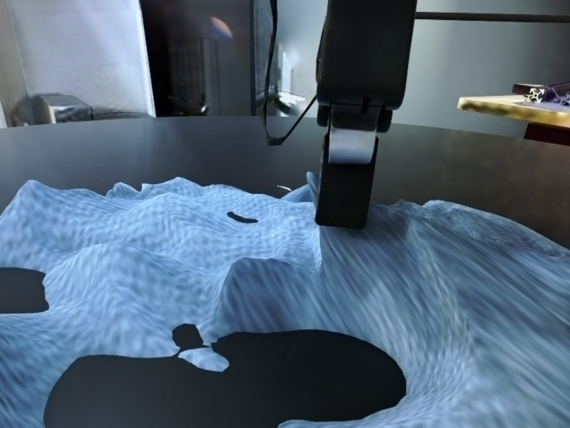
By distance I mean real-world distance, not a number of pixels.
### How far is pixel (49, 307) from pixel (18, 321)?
Looks like 1.9 cm.

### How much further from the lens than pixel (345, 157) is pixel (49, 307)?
Approximately 3.4 cm.

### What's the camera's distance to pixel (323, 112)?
It's 13.1 cm away.

